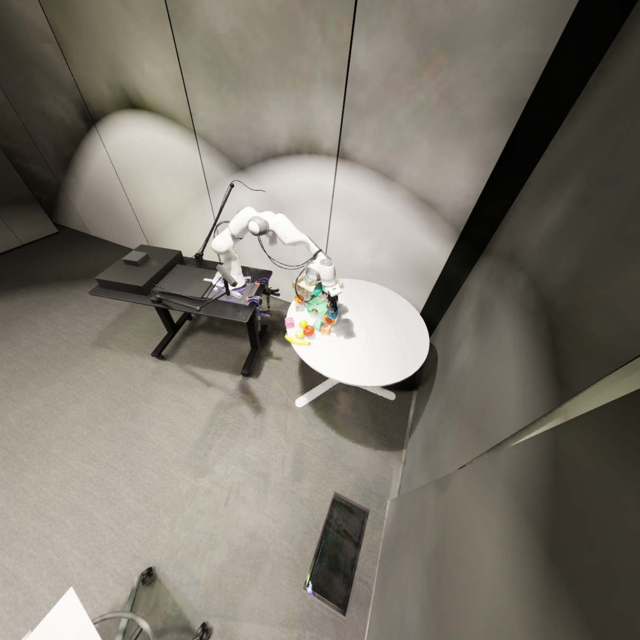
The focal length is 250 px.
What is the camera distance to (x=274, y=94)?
1.615 m

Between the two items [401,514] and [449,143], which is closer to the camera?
[401,514]

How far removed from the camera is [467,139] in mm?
1432

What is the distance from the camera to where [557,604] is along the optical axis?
464 mm

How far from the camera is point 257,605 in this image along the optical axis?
4.327ft

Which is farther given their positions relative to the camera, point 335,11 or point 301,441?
point 301,441

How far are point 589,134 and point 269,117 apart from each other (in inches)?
68.75

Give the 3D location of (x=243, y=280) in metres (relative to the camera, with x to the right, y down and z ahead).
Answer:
(-0.560, -0.296, 1.769)

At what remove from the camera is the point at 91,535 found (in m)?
1.432

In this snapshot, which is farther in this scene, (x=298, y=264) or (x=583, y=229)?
(x=298, y=264)

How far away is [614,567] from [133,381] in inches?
104.87

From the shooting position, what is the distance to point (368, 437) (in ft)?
6.407

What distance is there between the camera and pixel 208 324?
8.523ft

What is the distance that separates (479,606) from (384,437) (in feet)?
4.430

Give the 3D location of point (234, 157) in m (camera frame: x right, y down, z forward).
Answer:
(-0.714, -1.357, 1.997)

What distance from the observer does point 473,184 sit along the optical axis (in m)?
1.559

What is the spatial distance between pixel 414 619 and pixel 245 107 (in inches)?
111.65
